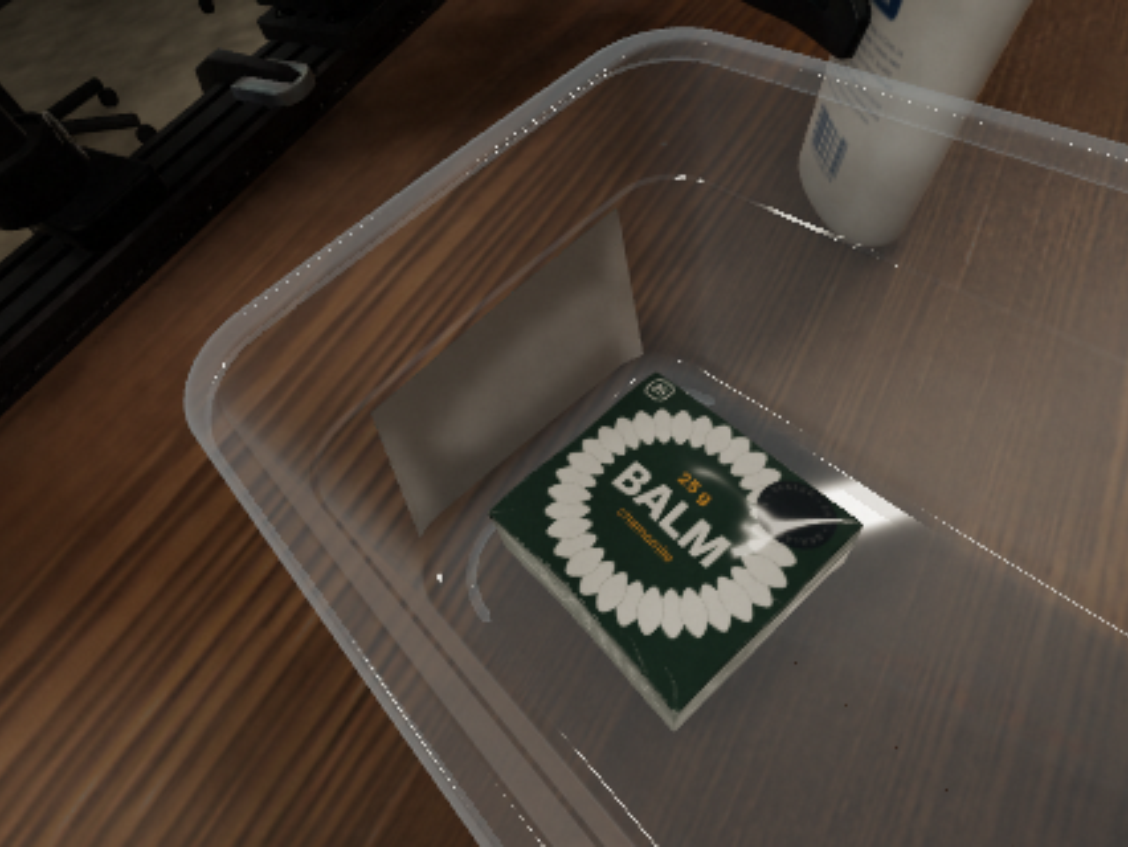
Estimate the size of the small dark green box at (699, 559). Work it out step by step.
Real size ≈ 6.5 cm
Edge pixels: (577, 437), (772, 632)
Size in pixels = √((772 - 577)² + (632 - 437)²) = 276 px
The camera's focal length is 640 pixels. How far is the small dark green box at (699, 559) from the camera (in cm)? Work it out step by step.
Depth = focal length × real size / size in pixels = 640 × 6.5 / 276 = 15.1 cm
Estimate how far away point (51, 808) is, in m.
0.17
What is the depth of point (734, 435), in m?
0.16
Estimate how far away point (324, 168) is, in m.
0.32
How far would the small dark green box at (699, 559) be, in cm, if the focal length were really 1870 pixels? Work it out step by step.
Depth = focal length × real size / size in pixels = 1870 × 6.5 / 276 = 44.0 cm
